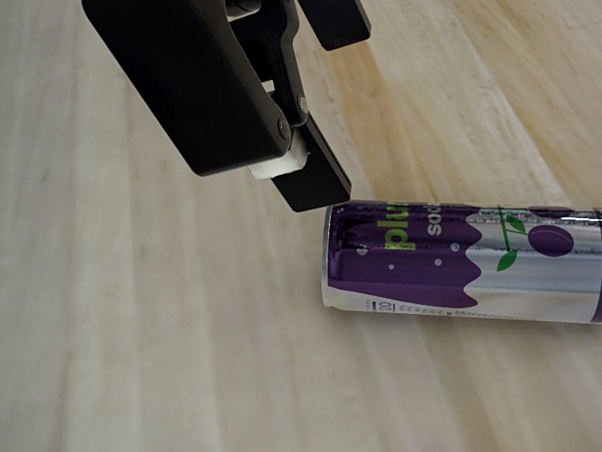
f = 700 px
What's the distance to pixel (x=508, y=98) from the camera position? Answer in inches. Pixel (x=508, y=98) appears at a camera distance of 17.2 in.
What's the distance to pixel (x=132, y=168) from the camera position? Answer in inches. Pixel (x=132, y=168) appears at a camera distance of 16.8 in.
What's the distance to the soda can located at (x=481, y=273) from the camera position? Answer in inches. The soda can located at (x=481, y=273) appears at a camera distance of 11.8 in.
What's the distance to pixel (x=29, y=146) from the camera position? Answer in inches. Pixel (x=29, y=146) appears at a camera distance of 17.6 in.
What's the distance to pixel (x=383, y=366) from the camera position? Answer in inches. Pixel (x=383, y=366) appears at a camera distance of 12.8 in.
What's the distance to pixel (x=163, y=120) from the camera position? Answer in inches. Pixel (x=163, y=120) appears at a camera distance of 7.1 in.
how far away is pixel (x=207, y=420) from the camera in this shot
Answer in inches. In this image, the depth of pixel (x=207, y=420) is roughly 12.4 in.
is pixel (x=561, y=419) closer than 5.4 in to the camera
Write 1 for yes and 0 for no. 0
